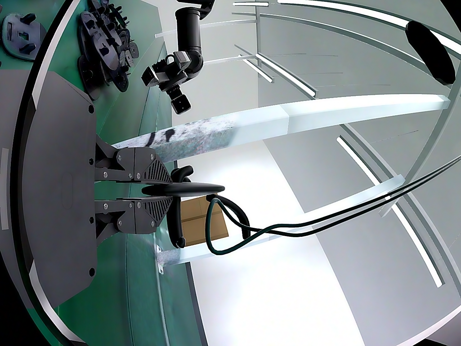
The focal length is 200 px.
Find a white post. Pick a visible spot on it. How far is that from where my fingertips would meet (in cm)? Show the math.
Where the fingertips would meet: pixel (160, 190), depth ~ 20.4 cm
White post: pixel (166, 142), depth ~ 29.1 cm
Forward = object depth - fingertip depth = 29.1 - 20.4 = 8.7 cm
Right of the fingertips ~ -2.2 cm
Down from the fingertips ~ -6.4 cm
Straight-line distance = sqrt(forward**2 + right**2 + down**2) = sqrt(8.7**2 + (-2.2)**2 + (-6.4)**2) = 11.0 cm
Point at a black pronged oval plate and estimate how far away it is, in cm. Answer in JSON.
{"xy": [186, 187], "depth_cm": 20.5}
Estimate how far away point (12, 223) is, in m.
0.008
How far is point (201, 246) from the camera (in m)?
0.658
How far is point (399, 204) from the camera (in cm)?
85.2
